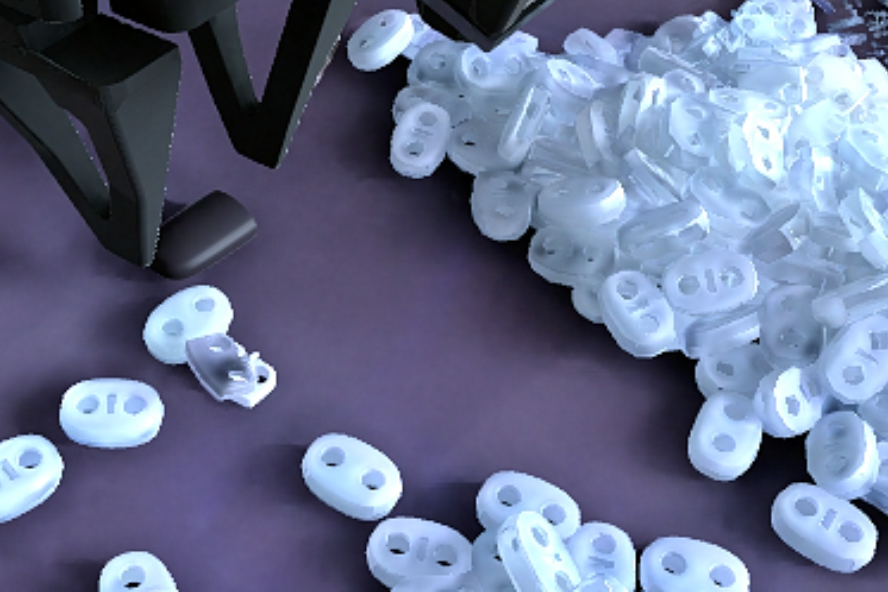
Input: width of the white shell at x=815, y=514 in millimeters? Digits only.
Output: 15
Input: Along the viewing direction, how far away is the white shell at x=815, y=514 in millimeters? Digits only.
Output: 293
